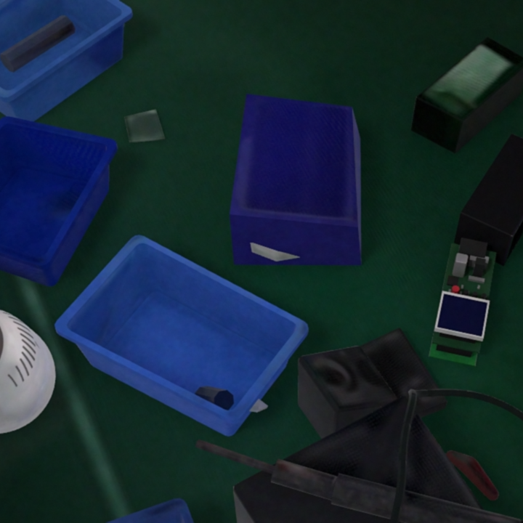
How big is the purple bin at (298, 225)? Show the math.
Actual size ≈ 13.1 cm
Opposite edges: (295, 99), (295, 265)
Size in the image = 265 - 99 = 166 px
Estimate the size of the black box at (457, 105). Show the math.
Actual size ≈ 11.0 cm
Opposite edges: (422, 137), (515, 53)
Size in the image = sqrt((515 - 422)^2 + (137 - 53)^2) = 125 px
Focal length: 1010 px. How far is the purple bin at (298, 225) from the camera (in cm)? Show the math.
Distance from the camera = focal length * actual size / size in the image = 1010 * 13.1 / 166 = 79.7 cm
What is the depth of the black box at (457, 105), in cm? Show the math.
Distance from the camera = focal length * actual size / size in the image = 1010 * 11.0 / 125 = 88.9 cm
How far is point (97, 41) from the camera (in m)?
0.846
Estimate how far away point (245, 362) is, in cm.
72.2
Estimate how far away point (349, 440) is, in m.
0.606
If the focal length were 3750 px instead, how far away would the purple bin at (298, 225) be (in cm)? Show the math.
Distance from the camera = focal length * actual size / size in the image = 3750 * 13.1 / 166 = 295.9 cm
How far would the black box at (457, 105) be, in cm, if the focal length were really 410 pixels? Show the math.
Distance from the camera = focal length * actual size / size in the image = 410 * 11.0 / 125 = 36.1 cm
